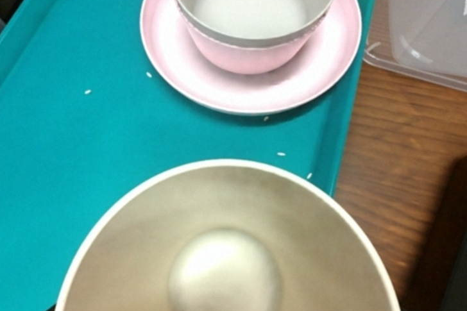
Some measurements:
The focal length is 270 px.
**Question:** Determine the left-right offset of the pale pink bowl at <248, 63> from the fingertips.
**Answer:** right 0.8 inches

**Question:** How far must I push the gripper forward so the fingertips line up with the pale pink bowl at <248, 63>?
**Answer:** approx. 5.9 inches

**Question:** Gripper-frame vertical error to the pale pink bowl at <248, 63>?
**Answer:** up 2.7 inches

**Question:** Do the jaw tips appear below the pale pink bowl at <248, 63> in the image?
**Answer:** yes

